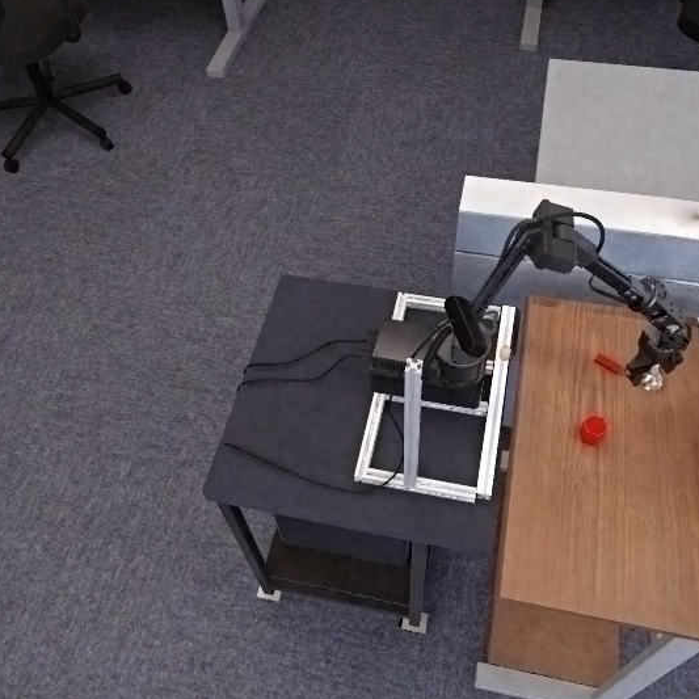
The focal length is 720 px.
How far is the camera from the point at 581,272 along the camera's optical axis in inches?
57.33

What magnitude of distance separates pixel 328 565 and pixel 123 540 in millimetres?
594

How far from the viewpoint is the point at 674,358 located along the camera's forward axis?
3.795 ft

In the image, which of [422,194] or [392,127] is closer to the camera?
[422,194]

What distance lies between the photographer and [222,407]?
2.14m

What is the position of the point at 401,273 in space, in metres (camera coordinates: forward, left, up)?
(2.397, -0.176, 0.257)

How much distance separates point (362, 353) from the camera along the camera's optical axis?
1.39 m

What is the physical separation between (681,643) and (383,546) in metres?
0.64

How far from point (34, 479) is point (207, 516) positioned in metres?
0.52

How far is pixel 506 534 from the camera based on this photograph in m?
1.15

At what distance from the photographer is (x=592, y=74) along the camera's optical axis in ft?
5.97

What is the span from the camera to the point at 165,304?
2.38 meters

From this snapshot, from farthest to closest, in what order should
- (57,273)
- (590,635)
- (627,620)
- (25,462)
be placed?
(57,273) > (25,462) > (590,635) > (627,620)

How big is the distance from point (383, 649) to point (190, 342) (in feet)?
3.57

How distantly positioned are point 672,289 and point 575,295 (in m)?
0.19

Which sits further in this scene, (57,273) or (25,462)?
(57,273)

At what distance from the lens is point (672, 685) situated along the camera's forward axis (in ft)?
5.44

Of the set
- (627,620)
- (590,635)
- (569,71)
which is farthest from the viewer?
(569,71)

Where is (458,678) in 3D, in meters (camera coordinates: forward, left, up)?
(1.694, -0.254, -0.766)

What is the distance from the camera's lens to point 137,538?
1931 mm

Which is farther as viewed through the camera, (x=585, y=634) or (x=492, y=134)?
(x=492, y=134)

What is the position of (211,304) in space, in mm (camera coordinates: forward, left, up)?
(2366, 453, 149)

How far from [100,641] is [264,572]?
0.50 m
